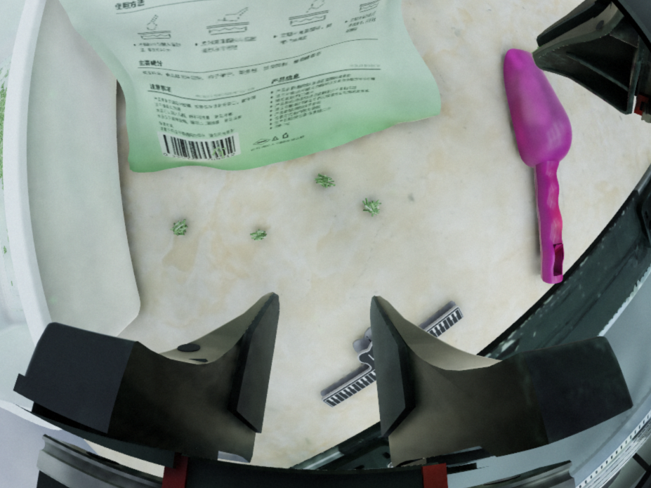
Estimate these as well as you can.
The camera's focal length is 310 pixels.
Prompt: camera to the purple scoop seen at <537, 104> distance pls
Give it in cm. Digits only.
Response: 20.6

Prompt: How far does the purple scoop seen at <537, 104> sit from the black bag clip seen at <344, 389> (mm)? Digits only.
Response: 304

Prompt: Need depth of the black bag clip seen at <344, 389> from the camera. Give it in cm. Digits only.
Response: 25.8

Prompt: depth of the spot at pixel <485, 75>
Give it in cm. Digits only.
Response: 23.5

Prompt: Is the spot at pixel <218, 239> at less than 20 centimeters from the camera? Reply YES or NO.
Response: NO

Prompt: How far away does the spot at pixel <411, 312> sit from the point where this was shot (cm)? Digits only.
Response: 26.2

